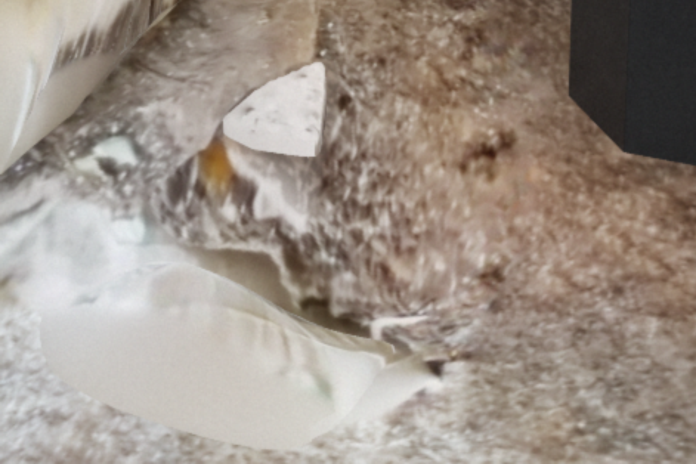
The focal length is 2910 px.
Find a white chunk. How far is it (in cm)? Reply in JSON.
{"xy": [275, 110], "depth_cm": 226.9}
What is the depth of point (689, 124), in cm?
214.5
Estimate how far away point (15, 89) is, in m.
2.124
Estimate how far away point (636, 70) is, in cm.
213.3
